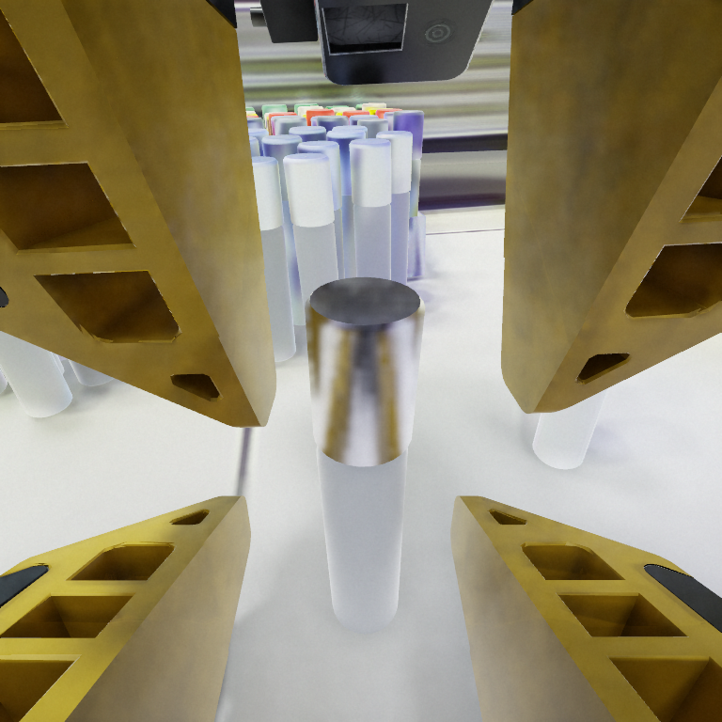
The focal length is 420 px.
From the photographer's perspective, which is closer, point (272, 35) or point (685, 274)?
point (685, 274)

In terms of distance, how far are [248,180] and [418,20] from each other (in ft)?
0.22

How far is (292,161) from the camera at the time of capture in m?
0.14

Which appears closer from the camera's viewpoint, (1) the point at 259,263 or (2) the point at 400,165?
(1) the point at 259,263

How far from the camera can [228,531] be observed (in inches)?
3.16

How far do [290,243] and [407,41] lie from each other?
3.80 inches

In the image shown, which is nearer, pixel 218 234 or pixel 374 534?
pixel 218 234

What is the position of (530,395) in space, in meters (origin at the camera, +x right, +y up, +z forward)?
(0.026, -0.005, 0.065)

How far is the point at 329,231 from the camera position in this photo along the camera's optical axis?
0.16m

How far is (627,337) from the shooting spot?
52 mm

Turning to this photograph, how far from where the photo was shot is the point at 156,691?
5.4 cm

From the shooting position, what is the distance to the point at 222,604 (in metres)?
0.08

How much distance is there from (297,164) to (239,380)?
111 mm

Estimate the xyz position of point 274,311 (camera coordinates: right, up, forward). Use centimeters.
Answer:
(-3.5, 2.0, 17.3)

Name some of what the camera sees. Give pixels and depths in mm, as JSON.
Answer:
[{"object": "frosted vial", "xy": [371, 544], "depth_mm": 75}, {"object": "cylindrical cap", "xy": [363, 391], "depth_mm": 55}]

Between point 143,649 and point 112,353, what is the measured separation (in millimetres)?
36

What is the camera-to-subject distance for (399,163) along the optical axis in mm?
189

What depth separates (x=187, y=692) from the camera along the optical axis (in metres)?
0.06
